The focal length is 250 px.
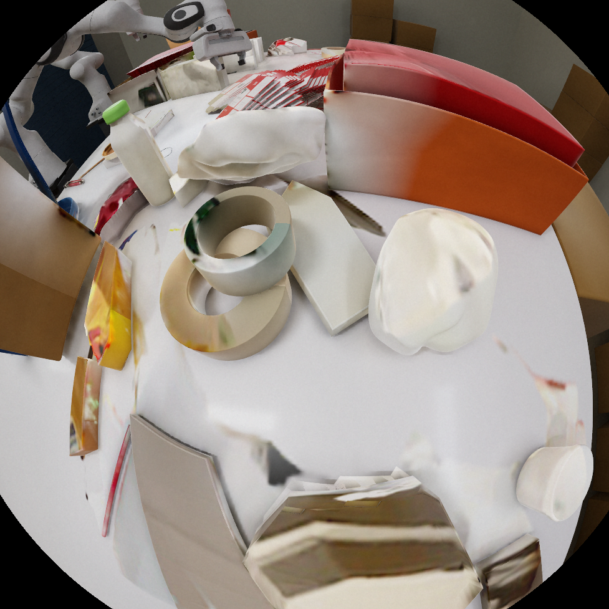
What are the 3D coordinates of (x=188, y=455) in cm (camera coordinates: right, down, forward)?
(-11.7, 15.1, 20.2)

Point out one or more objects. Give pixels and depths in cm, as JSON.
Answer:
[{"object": "beige tape roll", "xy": [243, 321], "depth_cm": 22.1}, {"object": "orange yellow box", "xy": [115, 333], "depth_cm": 24.1}]

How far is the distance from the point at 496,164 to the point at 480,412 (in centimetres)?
30.2

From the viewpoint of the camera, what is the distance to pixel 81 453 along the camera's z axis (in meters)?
0.195

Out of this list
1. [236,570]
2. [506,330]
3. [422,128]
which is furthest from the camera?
[506,330]

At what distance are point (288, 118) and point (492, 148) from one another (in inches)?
9.54

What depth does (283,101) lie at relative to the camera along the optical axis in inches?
14.80

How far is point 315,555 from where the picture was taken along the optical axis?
0.120 m

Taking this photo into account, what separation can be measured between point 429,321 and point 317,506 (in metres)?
0.174

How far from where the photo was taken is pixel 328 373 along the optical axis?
24.3 centimetres

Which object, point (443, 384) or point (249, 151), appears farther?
point (443, 384)

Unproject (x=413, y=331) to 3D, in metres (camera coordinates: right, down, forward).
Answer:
(0.082, 0.021, 0.177)

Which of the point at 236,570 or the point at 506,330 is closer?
the point at 236,570

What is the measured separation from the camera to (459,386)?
0.225 m

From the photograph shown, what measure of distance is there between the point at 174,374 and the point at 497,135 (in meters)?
0.468

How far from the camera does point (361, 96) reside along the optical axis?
0.645ft

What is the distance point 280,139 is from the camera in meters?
0.209

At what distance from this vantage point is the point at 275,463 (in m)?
0.212
